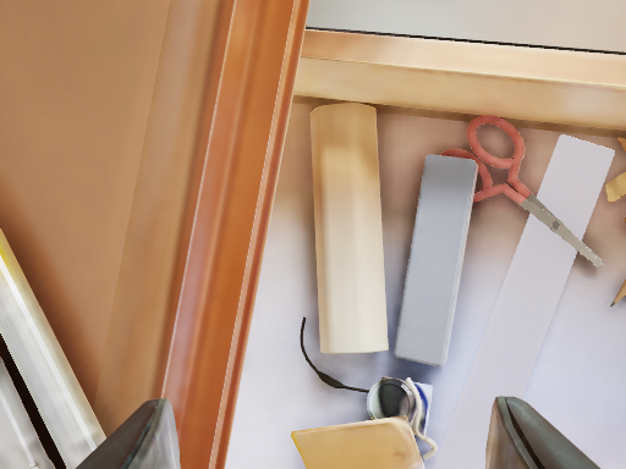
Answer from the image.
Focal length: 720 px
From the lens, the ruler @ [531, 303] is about 14.3 inches away.
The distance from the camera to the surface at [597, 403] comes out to 14.0 inches.
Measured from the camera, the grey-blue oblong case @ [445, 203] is 14.3 inches away.
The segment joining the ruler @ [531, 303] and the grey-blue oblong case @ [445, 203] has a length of 2.6 inches.
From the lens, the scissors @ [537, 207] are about 14.3 inches away.
